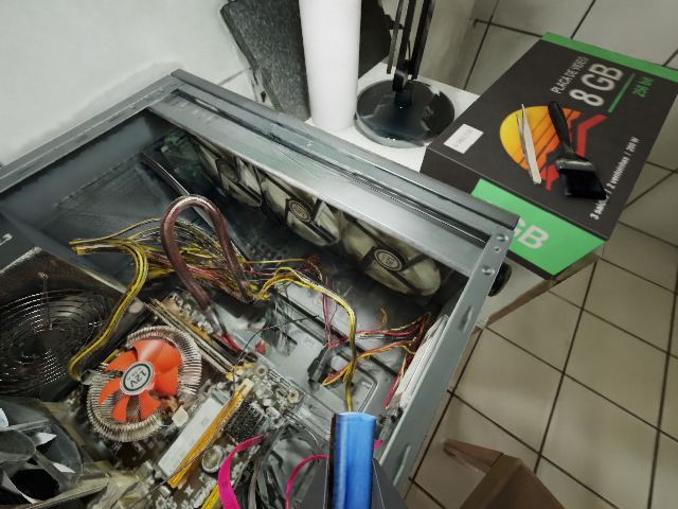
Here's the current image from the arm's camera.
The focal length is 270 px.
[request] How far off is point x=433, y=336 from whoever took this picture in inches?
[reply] 9.3 inches
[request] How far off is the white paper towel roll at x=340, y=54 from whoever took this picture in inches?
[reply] 12.8 inches
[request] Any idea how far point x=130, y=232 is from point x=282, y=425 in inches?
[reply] 12.6 inches
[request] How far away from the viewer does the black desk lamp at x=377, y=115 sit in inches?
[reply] 15.8 inches
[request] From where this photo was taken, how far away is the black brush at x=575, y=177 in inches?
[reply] 9.6 inches
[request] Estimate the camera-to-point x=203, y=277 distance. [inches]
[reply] 12.9 inches
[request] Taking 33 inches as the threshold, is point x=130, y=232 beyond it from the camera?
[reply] no
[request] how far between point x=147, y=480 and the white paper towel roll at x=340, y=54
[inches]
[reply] 19.6 inches
